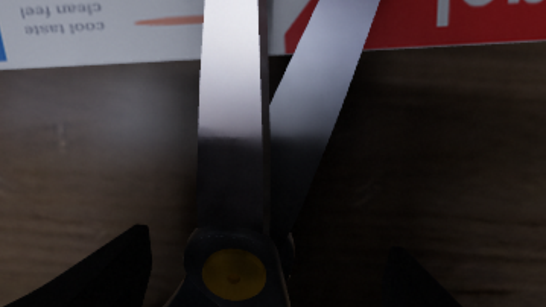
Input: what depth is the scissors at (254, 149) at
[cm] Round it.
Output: 9 cm
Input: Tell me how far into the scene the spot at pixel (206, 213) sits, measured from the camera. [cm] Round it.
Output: 10 cm
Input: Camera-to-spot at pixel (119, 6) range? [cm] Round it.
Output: 8 cm
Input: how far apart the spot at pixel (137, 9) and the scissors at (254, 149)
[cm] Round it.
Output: 3 cm
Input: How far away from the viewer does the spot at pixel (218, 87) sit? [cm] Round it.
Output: 8 cm
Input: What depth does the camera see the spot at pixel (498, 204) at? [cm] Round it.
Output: 12 cm
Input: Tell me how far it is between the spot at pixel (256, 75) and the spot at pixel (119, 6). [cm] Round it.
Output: 3 cm
